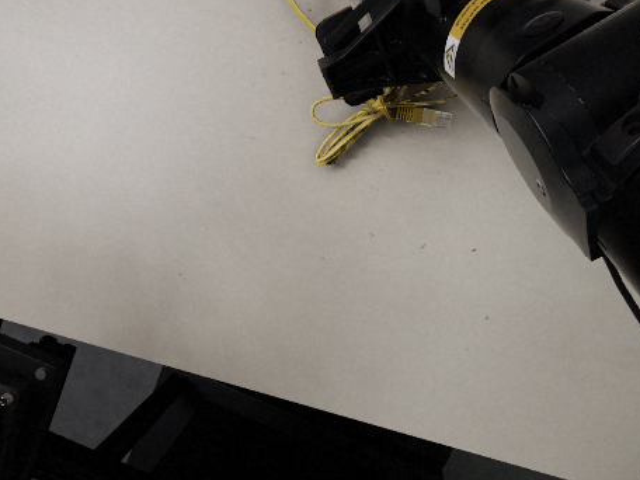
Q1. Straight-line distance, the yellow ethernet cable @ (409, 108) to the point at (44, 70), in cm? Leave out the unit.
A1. 28.5

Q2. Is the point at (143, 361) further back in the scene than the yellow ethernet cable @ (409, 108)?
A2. yes

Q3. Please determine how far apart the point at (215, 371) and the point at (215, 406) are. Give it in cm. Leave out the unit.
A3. 58.7

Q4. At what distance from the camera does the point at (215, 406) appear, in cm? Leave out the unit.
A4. 95.3

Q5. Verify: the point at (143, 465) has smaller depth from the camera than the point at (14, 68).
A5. no

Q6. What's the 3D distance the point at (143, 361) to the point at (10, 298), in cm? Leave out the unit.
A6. 86.2

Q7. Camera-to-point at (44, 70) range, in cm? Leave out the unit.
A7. 40.0

